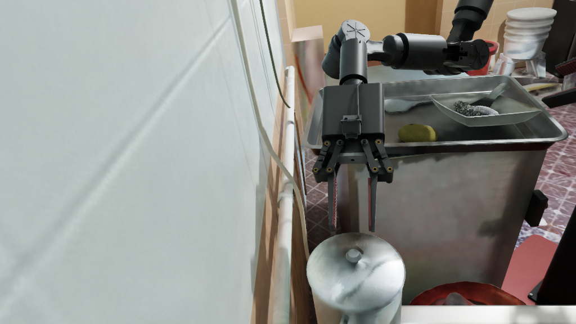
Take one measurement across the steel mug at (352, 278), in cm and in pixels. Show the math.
Actual span ≈ 12.0 cm
Edges: (307, 278), (405, 278)
Apparent span = 405 - 307 = 98 px
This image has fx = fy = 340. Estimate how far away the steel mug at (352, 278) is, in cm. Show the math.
Depth = focal length * actual span / apparent span = 340 * 12.0 / 98 = 41.6 cm
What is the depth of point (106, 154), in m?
0.173
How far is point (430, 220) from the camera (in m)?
0.953
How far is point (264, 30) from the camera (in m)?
0.867
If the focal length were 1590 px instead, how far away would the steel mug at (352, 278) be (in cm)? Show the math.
Depth = focal length * actual span / apparent span = 1590 * 12.0 / 98 = 194.7 cm
